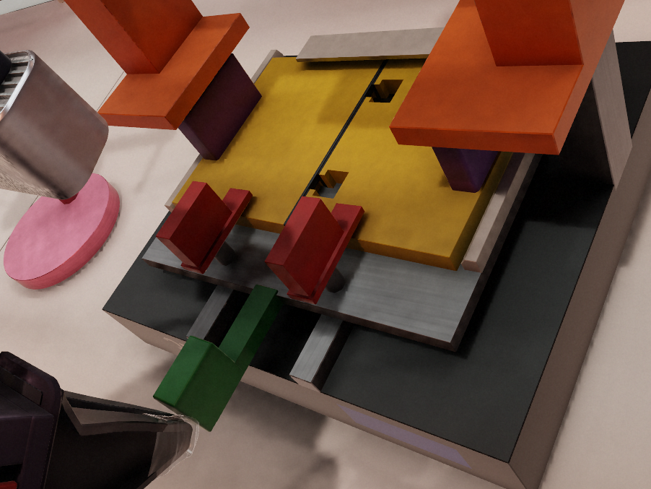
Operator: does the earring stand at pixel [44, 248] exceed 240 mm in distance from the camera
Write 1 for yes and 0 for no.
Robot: 1
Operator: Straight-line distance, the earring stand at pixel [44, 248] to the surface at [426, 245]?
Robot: 278 mm
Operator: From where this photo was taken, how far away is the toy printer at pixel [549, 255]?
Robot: 213 mm
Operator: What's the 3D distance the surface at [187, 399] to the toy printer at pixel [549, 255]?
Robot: 125 mm
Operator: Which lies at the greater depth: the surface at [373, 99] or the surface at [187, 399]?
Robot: the surface at [373, 99]
